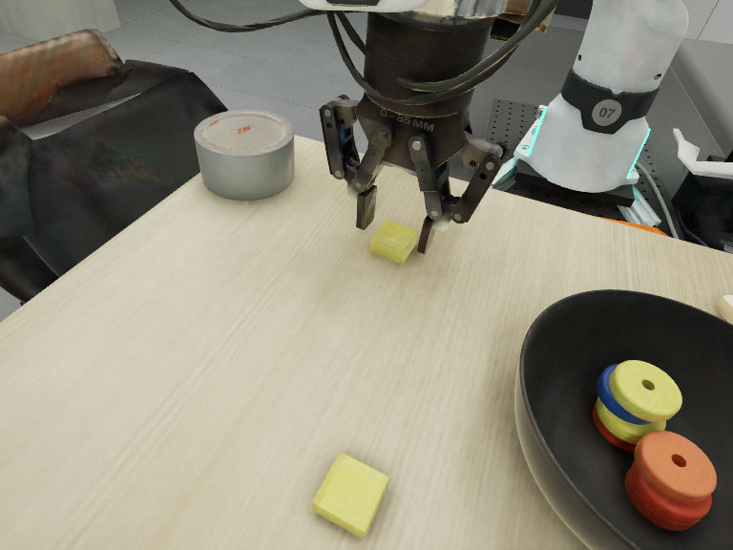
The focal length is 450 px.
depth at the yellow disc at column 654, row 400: 10.0 inches
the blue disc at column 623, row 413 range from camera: 10.3 inches
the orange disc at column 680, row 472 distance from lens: 9.3 inches
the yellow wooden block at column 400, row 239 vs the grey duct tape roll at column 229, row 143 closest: the yellow wooden block
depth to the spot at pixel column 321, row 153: 20.2 inches
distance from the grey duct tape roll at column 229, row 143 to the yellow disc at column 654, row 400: 16.9 inches
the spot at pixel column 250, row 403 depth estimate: 11.1 inches
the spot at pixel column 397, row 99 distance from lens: 10.8 inches
